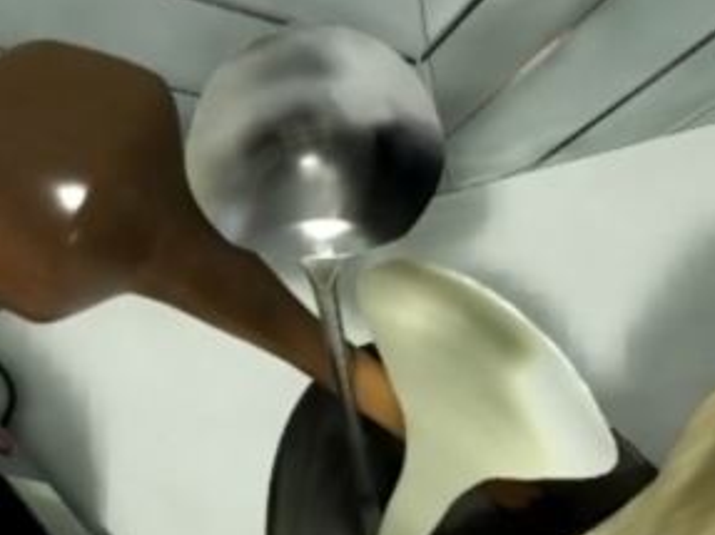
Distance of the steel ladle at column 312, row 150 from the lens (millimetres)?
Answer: approximately 196 mm
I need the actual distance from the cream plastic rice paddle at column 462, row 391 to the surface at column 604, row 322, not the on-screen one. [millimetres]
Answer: approximately 154 mm
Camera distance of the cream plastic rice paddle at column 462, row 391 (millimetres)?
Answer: approximately 234 mm
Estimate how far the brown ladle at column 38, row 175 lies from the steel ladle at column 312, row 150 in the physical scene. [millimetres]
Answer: approximately 67 mm
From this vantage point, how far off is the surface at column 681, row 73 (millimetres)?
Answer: approximately 352 mm
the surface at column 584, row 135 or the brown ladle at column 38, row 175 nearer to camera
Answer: the brown ladle at column 38, row 175
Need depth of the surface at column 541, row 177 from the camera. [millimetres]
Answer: approximately 399 mm
